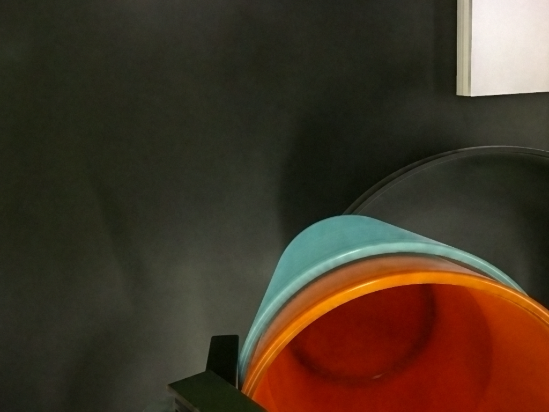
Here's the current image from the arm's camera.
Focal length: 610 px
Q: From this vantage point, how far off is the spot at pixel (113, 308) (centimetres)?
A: 32.1 centimetres.
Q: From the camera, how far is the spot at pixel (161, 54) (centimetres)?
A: 29.5 centimetres.
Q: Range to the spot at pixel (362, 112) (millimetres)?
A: 306 millimetres.
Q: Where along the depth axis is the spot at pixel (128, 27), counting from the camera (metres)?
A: 0.291 metres.
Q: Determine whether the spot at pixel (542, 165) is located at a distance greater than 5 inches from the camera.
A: Yes.
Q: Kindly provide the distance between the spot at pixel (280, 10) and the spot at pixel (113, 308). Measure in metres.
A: 0.174 metres.
